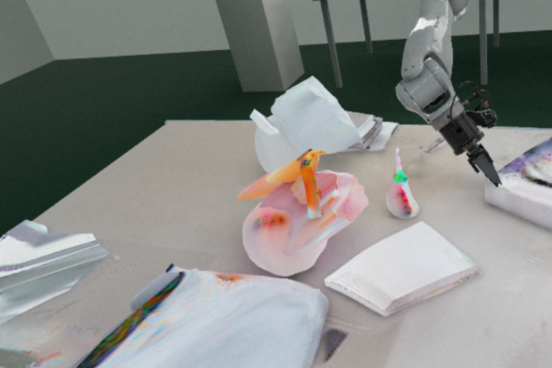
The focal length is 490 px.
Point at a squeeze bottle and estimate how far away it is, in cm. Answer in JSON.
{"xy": [399, 208], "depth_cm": 104.4}
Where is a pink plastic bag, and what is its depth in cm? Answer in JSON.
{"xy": [268, 230], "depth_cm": 90.9}
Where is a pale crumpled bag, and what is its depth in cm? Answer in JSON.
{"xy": [289, 124], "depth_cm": 117.7}
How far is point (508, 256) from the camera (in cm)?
91.1
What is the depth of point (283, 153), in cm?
123.0
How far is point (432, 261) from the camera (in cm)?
90.9
